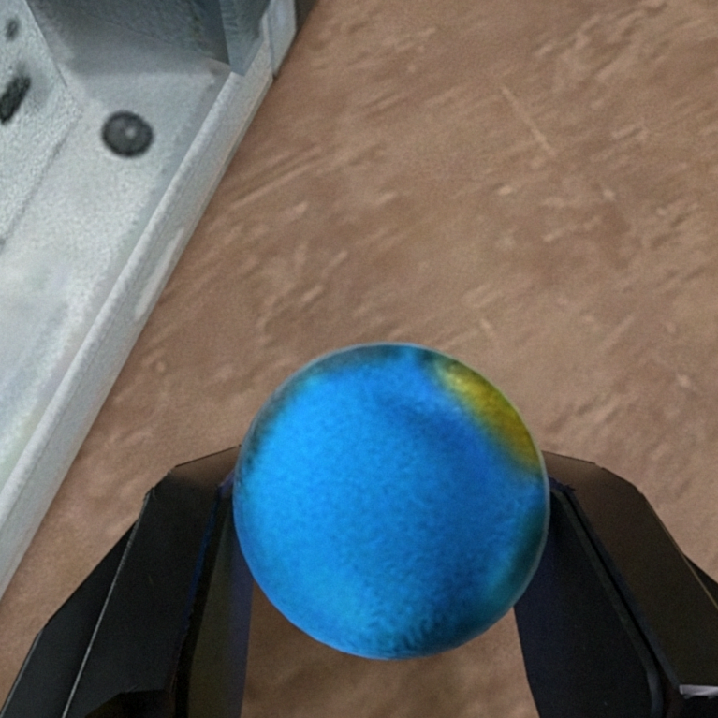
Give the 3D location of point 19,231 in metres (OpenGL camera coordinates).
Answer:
(-0.071, 0.026, -0.148)

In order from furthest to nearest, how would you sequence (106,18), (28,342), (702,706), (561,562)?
(106,18) → (28,342) → (561,562) → (702,706)

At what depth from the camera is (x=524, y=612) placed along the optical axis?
0.282 feet

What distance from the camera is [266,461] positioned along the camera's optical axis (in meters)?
0.074

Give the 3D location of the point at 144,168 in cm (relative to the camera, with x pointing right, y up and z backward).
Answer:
(-4.6, 4.1, -15.4)

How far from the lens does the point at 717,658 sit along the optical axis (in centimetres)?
5.4

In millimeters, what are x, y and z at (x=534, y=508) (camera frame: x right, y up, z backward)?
(18, -15, -74)

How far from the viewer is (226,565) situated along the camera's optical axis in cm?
7.0

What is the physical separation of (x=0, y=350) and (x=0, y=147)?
3.9cm

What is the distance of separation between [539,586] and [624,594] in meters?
0.021

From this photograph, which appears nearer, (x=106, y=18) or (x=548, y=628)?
(x=548, y=628)

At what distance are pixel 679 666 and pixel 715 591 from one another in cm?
2.0

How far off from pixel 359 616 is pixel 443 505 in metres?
0.014

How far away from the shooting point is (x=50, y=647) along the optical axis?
6.2 cm

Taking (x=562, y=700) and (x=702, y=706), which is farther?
(x=562, y=700)

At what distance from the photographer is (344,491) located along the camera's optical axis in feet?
0.241

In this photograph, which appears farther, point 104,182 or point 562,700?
point 104,182

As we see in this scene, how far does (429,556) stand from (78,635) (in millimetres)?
34

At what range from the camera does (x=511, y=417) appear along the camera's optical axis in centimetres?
7.7

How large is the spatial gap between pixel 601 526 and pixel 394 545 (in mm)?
20

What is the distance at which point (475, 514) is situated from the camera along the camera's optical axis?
7.3 cm

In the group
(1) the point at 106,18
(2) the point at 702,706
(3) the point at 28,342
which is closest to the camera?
(2) the point at 702,706

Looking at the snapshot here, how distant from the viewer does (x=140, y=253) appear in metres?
0.135
